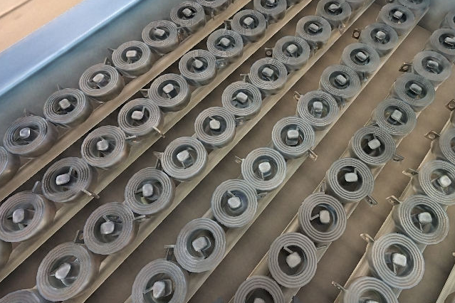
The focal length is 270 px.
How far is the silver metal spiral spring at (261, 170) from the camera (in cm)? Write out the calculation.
Physical size ≈ 2.2 cm
Endpoints: (242, 177), (286, 162)
Size in pixels = √((286 − 242)² + (177 − 162)²) = 46 px
Distance = focal length × physical size ÷ size in pixels = 270 × 2.2 ÷ 46 = 12.9 cm
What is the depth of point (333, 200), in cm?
12.4
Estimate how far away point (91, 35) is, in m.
0.154
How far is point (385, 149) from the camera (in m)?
0.134
